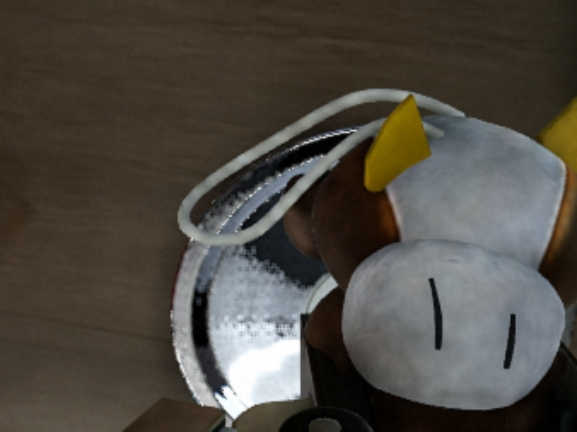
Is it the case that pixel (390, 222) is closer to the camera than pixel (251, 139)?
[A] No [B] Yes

[B] Yes

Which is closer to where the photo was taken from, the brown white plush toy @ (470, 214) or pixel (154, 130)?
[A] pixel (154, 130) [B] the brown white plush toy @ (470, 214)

[B] the brown white plush toy @ (470, 214)

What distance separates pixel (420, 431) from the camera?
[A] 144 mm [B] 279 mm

[A] 144 mm

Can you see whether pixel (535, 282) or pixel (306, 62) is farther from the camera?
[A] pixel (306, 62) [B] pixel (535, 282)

[A] pixel (306, 62)

